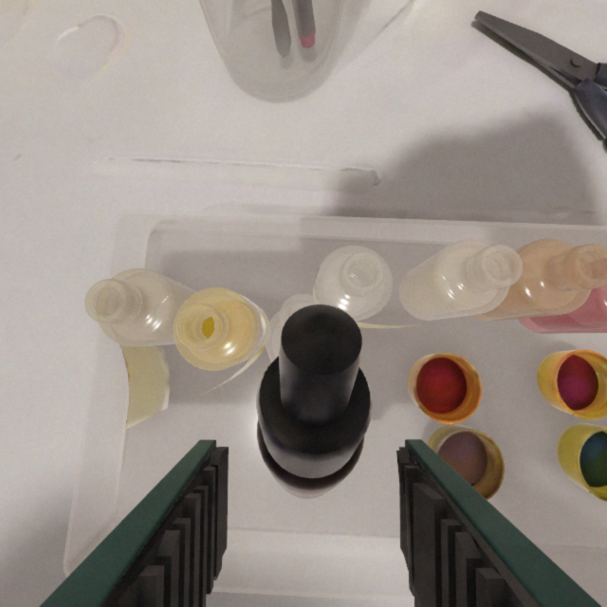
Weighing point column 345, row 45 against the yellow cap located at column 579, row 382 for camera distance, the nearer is the yellow cap located at column 579, row 382.
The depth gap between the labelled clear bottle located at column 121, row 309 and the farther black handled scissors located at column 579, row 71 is 61 millimeters.
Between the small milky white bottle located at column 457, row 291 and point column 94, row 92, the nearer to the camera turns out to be the small milky white bottle located at column 457, row 291.
